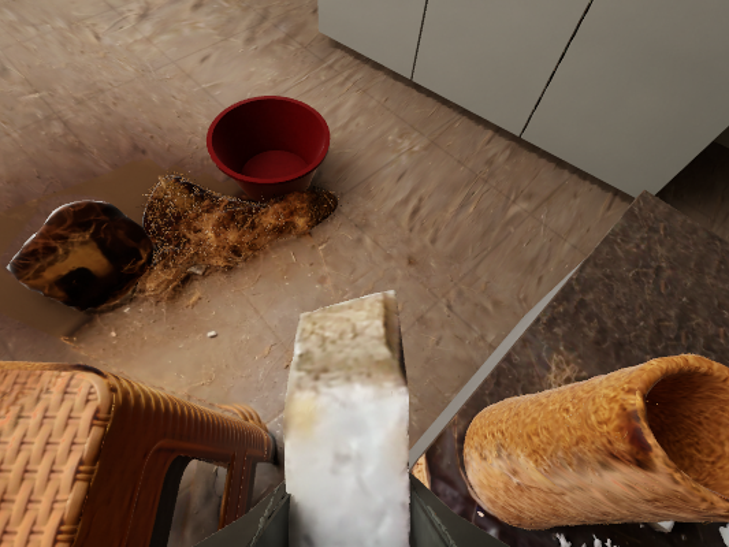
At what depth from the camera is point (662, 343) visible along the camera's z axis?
505mm

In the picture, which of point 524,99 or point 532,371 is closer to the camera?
point 532,371

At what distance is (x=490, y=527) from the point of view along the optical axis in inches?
15.57

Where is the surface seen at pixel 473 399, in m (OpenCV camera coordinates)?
(0.120, 0.140, 0.454)

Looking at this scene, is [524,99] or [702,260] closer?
[702,260]

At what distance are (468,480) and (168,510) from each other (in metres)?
0.300

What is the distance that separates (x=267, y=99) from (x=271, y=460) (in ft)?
2.937

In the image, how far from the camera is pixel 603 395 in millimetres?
232

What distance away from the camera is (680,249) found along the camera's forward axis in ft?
1.896

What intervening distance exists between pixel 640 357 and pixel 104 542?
56.5 centimetres

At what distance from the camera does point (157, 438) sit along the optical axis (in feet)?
1.223

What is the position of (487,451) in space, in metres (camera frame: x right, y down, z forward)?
(0.108, 0.157, 0.363)

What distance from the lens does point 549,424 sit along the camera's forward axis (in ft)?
0.909

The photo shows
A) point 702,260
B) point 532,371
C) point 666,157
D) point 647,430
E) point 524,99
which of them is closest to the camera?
point 647,430

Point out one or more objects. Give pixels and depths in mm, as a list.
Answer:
- long block (356,402): 112 mm
- red basin (268,131): 1167 mm
- brown hollow cylinder (568,438): 255 mm

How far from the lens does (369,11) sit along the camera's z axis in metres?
1.267

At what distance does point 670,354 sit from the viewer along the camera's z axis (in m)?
0.499

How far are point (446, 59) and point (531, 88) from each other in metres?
0.266
